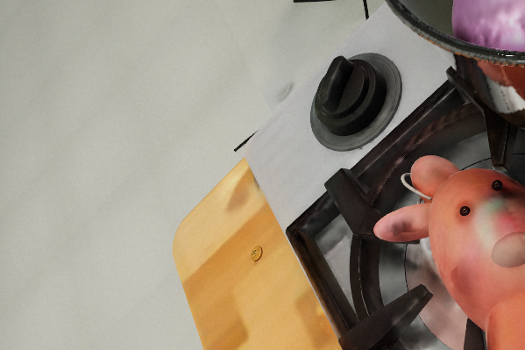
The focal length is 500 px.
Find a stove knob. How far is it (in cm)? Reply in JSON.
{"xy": [359, 82], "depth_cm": 22.1}
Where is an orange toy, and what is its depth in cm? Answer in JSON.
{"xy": [478, 251], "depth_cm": 14.2}
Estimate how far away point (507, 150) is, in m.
0.170
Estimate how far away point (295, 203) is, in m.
0.242
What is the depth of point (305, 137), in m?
0.250
